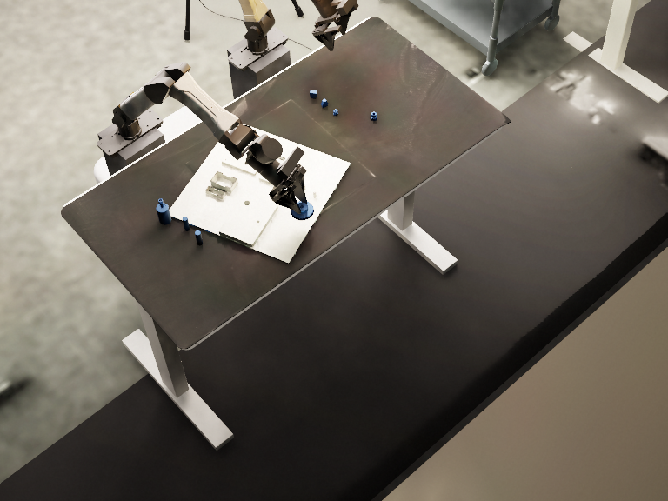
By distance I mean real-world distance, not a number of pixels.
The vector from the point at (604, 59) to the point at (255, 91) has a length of 1.72 meters.
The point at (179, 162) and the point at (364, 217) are 0.57 meters apart.
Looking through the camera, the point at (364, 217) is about 2.90 meters away.
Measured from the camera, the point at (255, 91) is 3.18 meters away.
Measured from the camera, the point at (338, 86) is 3.18 meters away.
